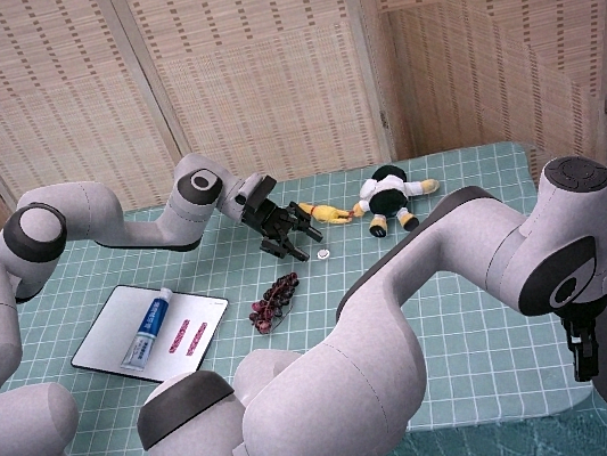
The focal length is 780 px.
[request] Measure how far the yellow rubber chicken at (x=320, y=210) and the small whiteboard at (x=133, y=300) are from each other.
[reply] ~47 cm
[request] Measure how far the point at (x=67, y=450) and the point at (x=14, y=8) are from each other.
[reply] ~90 cm
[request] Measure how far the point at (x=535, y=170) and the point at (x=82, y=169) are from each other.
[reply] ~112 cm
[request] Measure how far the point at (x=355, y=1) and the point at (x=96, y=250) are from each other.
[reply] ~86 cm
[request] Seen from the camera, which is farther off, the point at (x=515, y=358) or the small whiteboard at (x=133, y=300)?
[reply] Probably the small whiteboard at (x=133, y=300).
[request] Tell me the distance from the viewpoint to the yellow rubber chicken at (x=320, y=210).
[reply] It's roughly 179 cm from the lens.
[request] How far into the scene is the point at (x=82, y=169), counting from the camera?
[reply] 192 cm, roughly.
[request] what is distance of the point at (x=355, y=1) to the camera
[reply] I'd say 161 cm.
